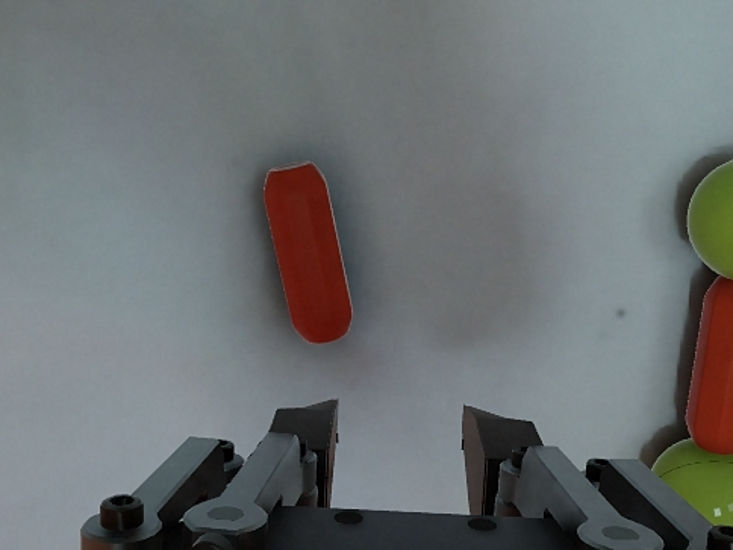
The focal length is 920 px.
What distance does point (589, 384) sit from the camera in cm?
28.1

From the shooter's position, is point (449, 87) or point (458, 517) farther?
point (449, 87)

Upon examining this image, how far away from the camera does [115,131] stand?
260 mm

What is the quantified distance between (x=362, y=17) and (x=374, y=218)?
2.23 inches

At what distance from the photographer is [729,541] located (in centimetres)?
11.3

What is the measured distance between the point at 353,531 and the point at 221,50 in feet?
0.530

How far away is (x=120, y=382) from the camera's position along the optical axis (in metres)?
0.280

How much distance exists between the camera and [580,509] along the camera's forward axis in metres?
0.128

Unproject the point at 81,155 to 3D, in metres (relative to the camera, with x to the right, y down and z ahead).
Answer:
(-0.082, -0.034, 0.262)

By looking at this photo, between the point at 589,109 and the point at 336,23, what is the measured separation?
7.5 centimetres

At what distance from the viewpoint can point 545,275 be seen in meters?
0.272

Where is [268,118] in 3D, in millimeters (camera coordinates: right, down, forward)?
(-28, -44, 259)

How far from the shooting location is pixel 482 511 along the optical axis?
0.571 feet

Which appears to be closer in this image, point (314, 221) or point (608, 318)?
point (314, 221)

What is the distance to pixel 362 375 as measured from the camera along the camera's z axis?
0.919 feet

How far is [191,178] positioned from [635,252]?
13.1 cm

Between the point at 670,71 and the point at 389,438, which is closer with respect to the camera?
the point at 670,71

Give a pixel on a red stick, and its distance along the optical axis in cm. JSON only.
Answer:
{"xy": [314, 321], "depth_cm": 25.7}
